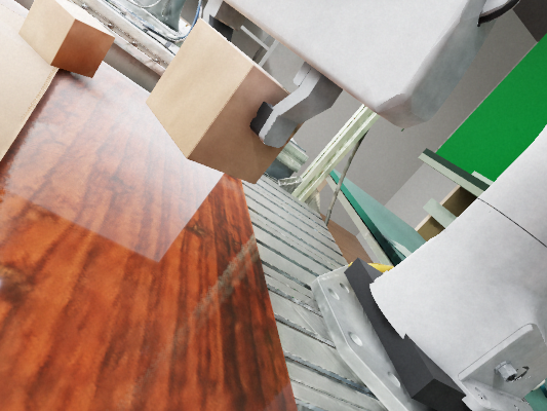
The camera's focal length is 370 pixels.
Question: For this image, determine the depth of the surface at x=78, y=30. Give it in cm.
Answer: 40.4

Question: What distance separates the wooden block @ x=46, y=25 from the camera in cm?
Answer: 40.4

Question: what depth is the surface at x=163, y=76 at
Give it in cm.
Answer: 22.0

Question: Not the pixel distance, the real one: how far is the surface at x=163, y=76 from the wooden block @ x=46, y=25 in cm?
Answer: 28.4

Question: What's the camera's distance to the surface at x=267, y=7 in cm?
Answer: 18.9

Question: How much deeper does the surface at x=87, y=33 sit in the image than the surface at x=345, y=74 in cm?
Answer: 25.7

